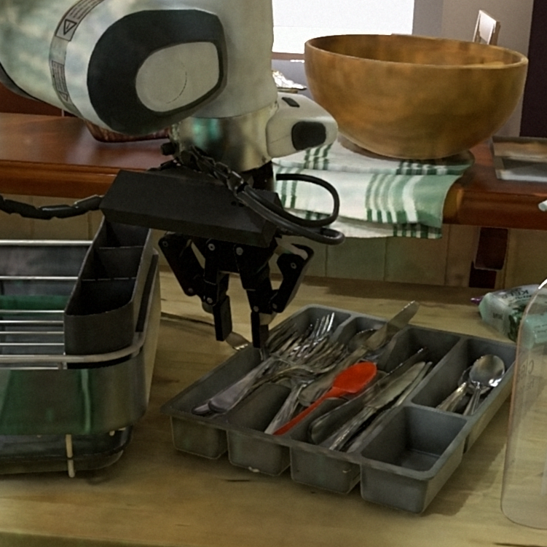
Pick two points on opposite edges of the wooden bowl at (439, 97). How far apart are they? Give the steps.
True size ~ 25.0 cm
Edges: (309, 90), (517, 104)
Size in pixels = sqrt((517 - 309)**2 + (104 - 90)**2) = 208 px
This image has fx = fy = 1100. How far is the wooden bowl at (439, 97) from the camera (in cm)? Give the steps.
Depth = focal length * true size / size in pixels = 1100 * 25.0 / 208 = 132.2 cm
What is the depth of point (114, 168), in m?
1.30
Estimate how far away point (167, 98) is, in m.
0.76
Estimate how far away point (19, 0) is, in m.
0.78
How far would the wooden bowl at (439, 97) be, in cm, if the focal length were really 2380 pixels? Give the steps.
Depth = focal length * true size / size in pixels = 2380 * 25.0 / 208 = 286.1 cm
